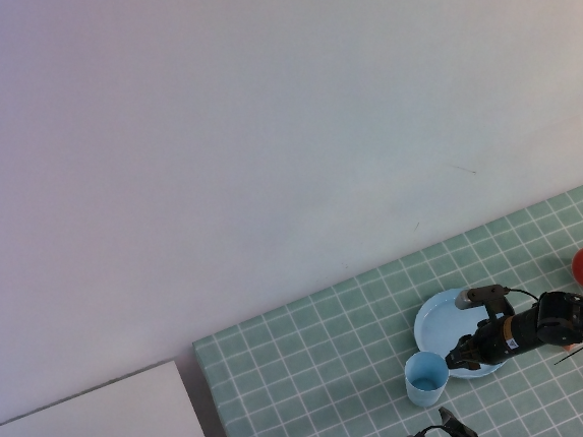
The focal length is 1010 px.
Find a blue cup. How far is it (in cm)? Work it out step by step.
Pixel: (434, 375)
Edge pixels: (426, 350), (426, 406)
Size in the image = 406 - 350 = 56 px
True size ≈ 9.6 cm
Depth = focal length * true size / size in the image = 1010 * 9.6 / 56 = 173.1 cm
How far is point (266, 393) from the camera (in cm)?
174.4
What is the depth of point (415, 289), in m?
1.882
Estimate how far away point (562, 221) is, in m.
1.987
